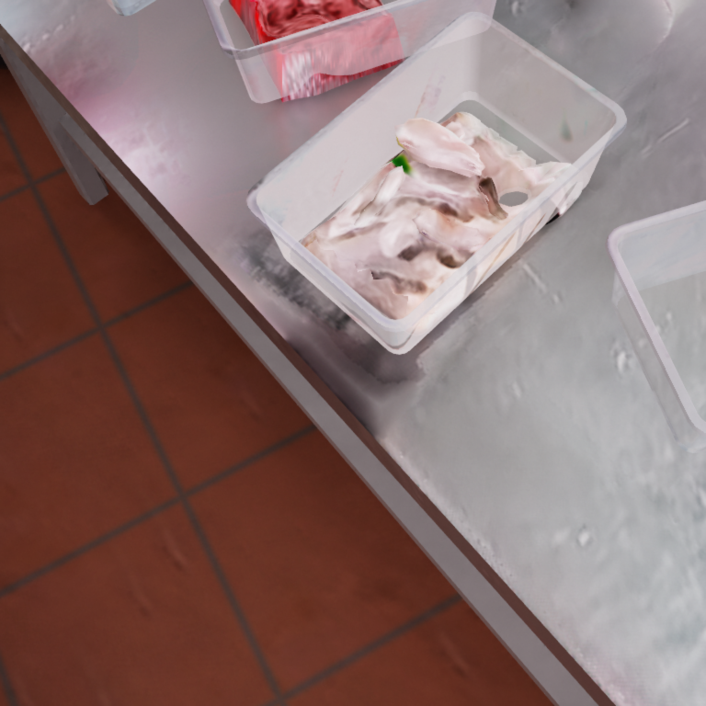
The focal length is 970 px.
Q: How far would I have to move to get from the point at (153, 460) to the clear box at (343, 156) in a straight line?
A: 86.6 cm
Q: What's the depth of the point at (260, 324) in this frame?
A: 60.6 cm
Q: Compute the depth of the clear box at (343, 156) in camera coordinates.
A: 58.0 cm
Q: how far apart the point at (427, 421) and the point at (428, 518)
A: 56.8 cm
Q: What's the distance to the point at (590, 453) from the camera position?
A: 52.9 cm
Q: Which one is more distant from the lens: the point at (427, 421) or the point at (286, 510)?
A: The point at (286, 510)
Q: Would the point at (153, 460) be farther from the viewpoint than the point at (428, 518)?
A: Yes
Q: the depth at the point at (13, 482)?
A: 135.8 cm
